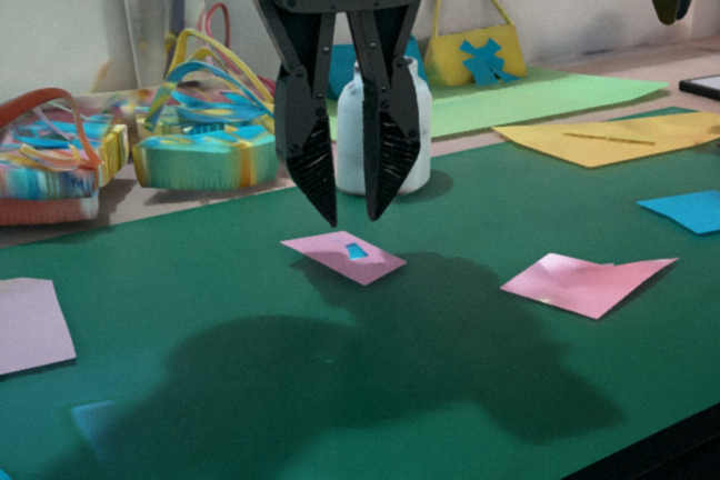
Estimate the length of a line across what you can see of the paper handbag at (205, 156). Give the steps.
Actual size ≈ 4.5 cm
Opposite edges: (201, 133), (211, 191)
Apparent size = sqrt((211 - 201)^2 + (191 - 133)^2) = 59 px
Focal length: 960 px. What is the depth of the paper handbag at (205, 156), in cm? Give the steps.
Distance from the camera = focal length * actual size / apparent size = 960 * 4.5 / 59 = 73.2 cm
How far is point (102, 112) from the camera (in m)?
0.779
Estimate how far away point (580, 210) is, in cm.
64.7
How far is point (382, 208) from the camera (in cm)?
56.3
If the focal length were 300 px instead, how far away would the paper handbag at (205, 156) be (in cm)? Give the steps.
Distance from the camera = focal length * actual size / apparent size = 300 * 4.5 / 59 = 22.9 cm
